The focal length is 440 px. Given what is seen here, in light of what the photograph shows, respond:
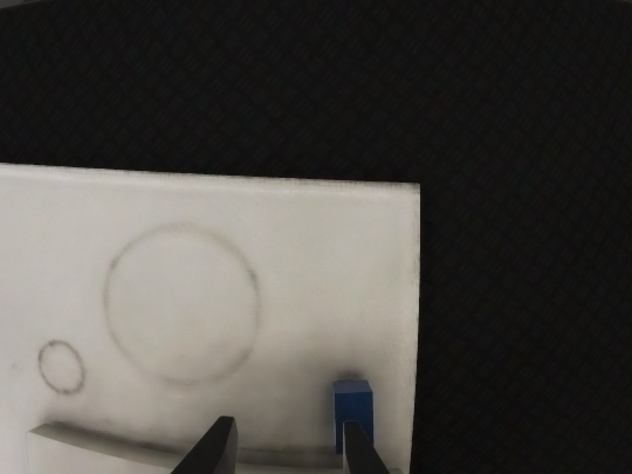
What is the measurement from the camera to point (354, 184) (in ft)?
0.541

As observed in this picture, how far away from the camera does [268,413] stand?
0.518 feet

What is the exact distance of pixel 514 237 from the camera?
0.556 ft

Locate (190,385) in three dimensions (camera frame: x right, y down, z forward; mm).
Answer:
(-47, 58, 159)

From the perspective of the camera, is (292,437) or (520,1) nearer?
(292,437)

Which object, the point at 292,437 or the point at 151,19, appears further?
the point at 151,19

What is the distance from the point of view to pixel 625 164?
17.2 centimetres

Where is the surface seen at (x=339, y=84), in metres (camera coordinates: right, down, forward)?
(0.010, -0.063, 0.175)

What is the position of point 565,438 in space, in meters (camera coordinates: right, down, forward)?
(0.107, 0.094, 0.162)

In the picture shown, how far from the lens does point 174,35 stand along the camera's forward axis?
178 millimetres

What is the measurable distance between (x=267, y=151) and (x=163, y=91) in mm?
54

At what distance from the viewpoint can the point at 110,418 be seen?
15.7cm

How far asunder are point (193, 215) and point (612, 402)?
0.200 metres

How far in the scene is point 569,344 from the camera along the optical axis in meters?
0.165

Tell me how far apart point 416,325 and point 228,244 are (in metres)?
0.076

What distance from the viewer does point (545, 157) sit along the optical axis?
0.565ft

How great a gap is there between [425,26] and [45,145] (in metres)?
0.183

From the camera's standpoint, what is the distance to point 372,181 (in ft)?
0.541

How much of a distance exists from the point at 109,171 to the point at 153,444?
0.111 meters

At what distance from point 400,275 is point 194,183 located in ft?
0.280
